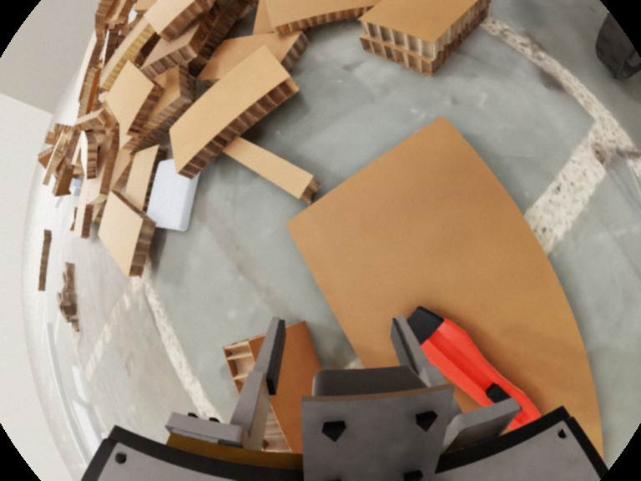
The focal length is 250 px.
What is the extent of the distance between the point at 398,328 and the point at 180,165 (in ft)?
0.97

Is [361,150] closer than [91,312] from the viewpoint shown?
Yes

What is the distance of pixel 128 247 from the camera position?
1.006 feet

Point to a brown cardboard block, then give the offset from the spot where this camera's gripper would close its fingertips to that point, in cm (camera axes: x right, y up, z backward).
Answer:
(193, 144), offset (-16.6, 16.7, -13.0)

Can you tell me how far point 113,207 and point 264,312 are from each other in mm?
348

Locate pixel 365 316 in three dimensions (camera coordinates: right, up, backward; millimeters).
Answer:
(36, -62, -199)

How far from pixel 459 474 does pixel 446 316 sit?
5.94 inches

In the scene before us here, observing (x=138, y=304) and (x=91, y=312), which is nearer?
(x=138, y=304)

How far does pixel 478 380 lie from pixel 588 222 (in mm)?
190

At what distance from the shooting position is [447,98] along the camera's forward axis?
0.715 feet

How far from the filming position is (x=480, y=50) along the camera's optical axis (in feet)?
0.67

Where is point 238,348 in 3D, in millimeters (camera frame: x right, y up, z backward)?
(-59, -78, -166)

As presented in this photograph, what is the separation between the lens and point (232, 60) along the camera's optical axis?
0.31 metres

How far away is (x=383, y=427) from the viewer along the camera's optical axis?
0.114 feet

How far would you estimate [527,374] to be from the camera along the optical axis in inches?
5.53

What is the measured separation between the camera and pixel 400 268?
0.19 m

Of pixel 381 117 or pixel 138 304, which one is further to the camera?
pixel 138 304

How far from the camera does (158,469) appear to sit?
3.7cm

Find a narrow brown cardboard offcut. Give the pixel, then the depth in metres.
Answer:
(256, 156), 0.261 metres
